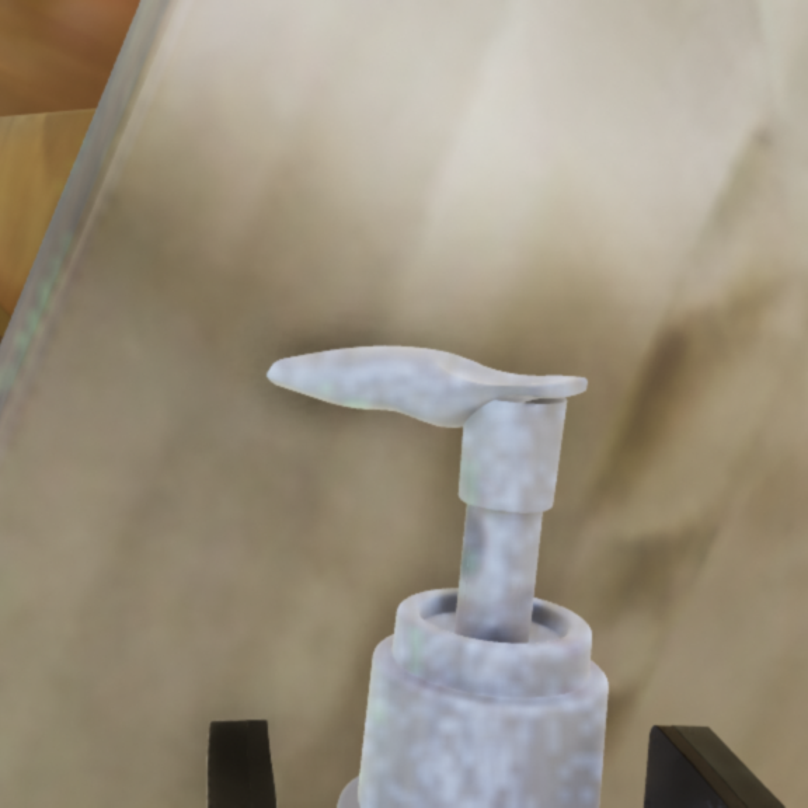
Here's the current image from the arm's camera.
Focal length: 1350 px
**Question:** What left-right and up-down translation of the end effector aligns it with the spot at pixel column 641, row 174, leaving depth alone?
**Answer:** 3.7cm to the right, then 7.5cm up.

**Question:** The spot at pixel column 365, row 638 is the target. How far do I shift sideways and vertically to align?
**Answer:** 0.4cm to the left, then 0.5cm up.

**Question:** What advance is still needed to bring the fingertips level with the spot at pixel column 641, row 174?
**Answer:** About 5.3cm.

